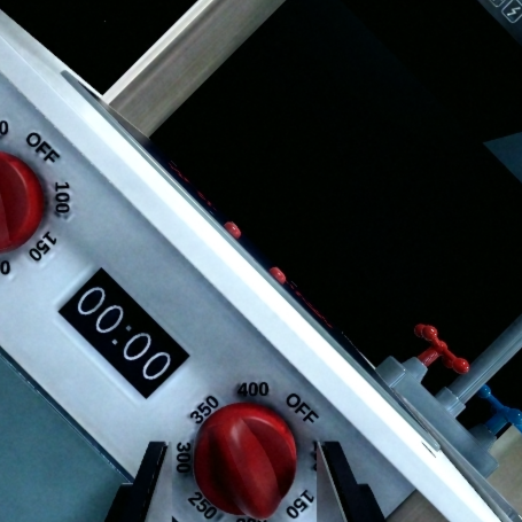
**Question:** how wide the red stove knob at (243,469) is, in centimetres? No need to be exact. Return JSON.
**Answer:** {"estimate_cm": 4}

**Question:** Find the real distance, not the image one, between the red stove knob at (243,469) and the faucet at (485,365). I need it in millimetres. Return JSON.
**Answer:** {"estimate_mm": 308}

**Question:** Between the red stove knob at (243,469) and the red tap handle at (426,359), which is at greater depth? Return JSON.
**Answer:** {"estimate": "red tap handle"}

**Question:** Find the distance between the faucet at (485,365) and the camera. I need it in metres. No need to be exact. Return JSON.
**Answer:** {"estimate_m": 0.34}

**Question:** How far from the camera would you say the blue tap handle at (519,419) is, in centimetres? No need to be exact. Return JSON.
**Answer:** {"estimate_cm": 32}

